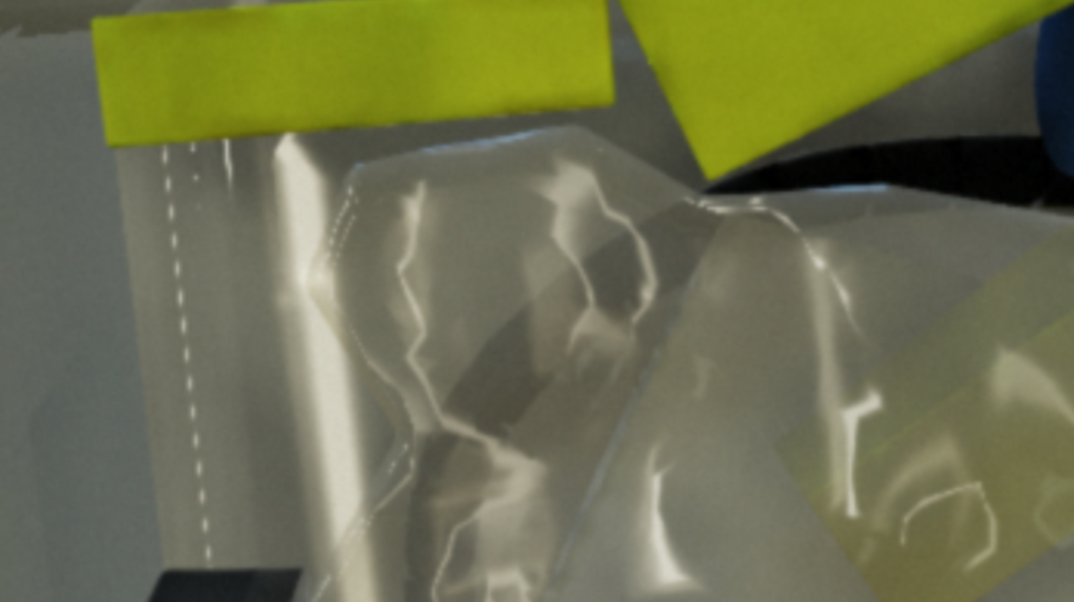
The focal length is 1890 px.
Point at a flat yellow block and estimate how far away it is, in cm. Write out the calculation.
Pixel: (399, 81)
Endpoints: (99, 83), (610, 45)
Span in the image = sqrt((610 - 99)^2 + (83 - 45)^2) = 512 px
Physical span: about 5.8 cm
Distance from the camera = focal length * physical span / span in the image = 1890 * 5.8 / 512 = 21.4 cm
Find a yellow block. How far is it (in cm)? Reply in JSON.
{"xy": [788, 20], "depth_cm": 21.9}
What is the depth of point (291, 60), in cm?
21.3
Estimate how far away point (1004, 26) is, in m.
0.217
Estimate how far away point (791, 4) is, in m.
0.219
